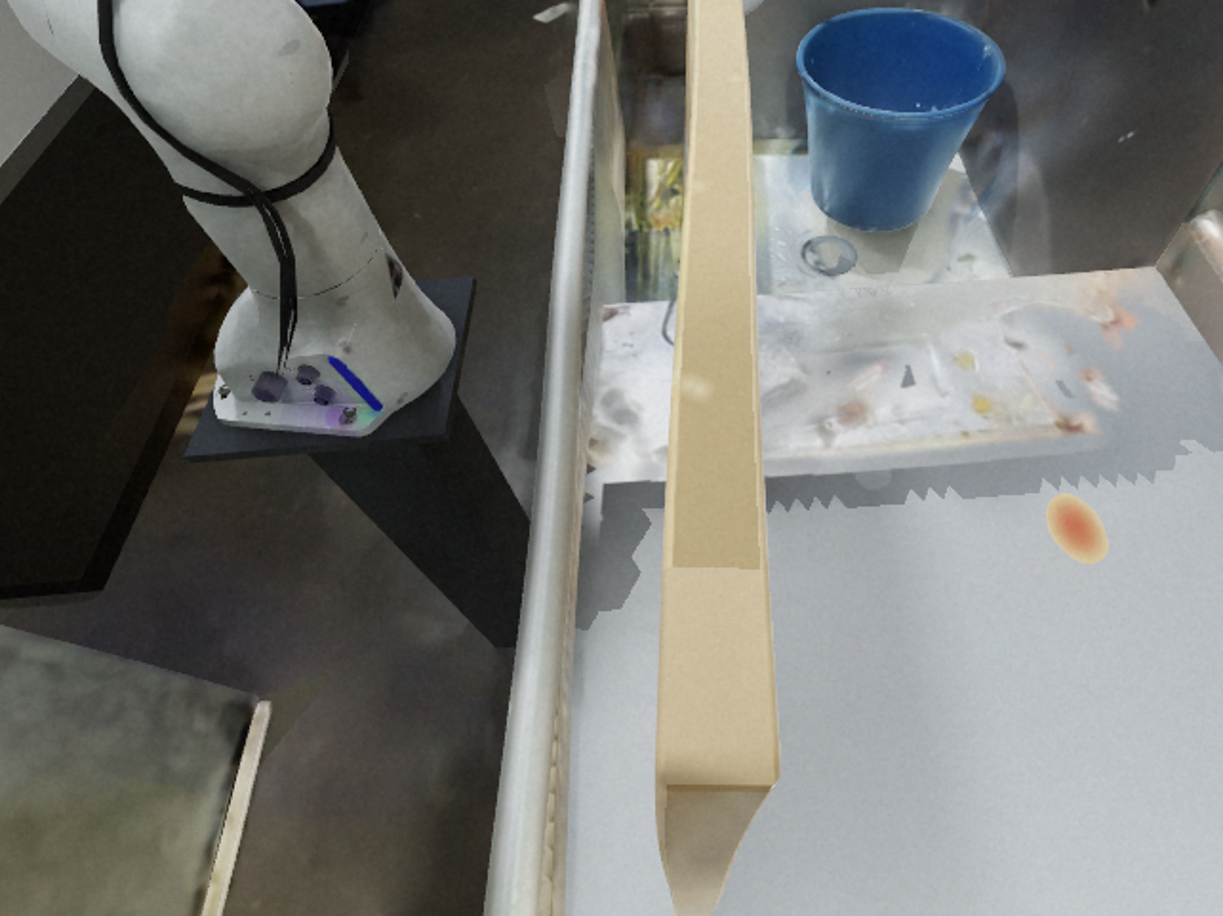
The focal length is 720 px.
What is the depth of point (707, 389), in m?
0.16
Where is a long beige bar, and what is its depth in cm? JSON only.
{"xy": [728, 619], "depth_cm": 12.9}
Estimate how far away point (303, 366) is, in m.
0.61
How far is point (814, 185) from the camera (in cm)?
117.0
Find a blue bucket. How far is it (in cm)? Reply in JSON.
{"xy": [865, 92], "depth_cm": 120.3}
